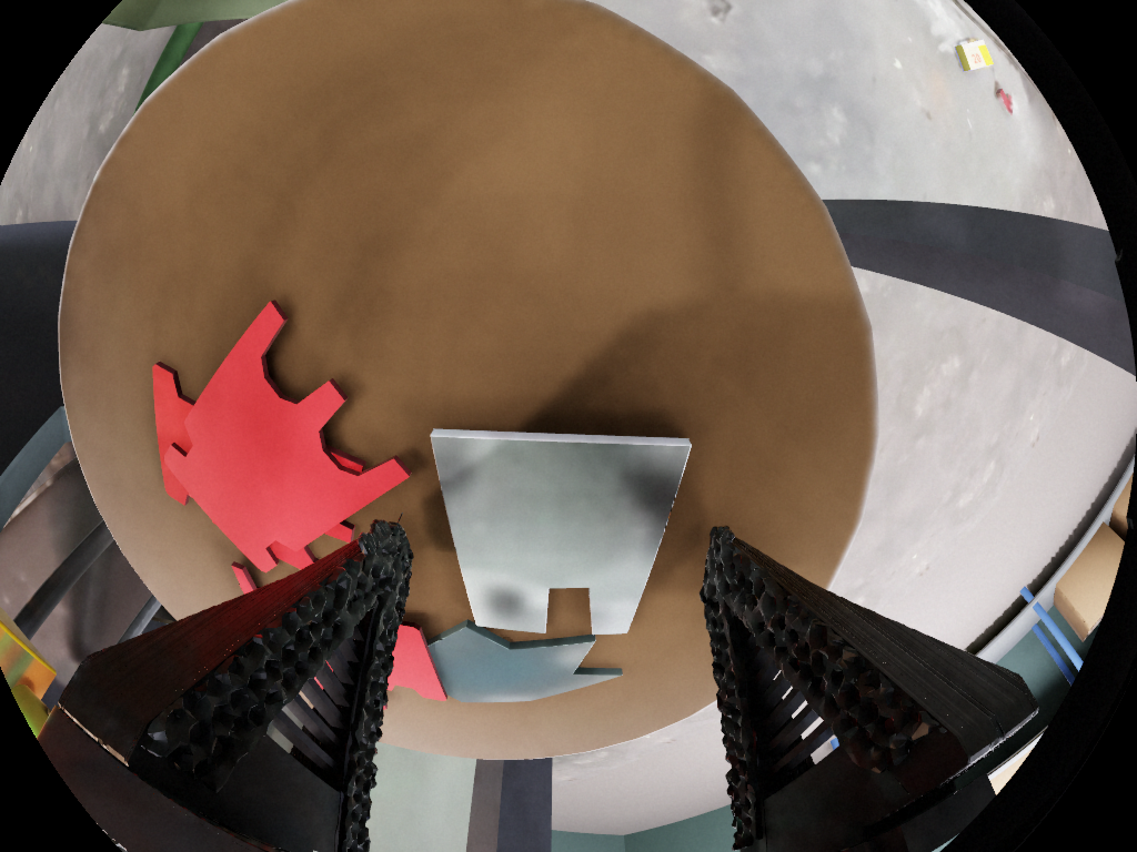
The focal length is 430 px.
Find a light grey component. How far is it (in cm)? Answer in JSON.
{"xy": [547, 489], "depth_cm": 9.3}
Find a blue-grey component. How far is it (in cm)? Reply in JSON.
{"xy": [463, 669], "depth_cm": 12.8}
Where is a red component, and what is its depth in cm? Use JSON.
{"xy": [261, 498], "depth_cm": 9.4}
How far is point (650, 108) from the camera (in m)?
0.061
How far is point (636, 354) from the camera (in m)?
0.083
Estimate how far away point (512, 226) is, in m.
0.072
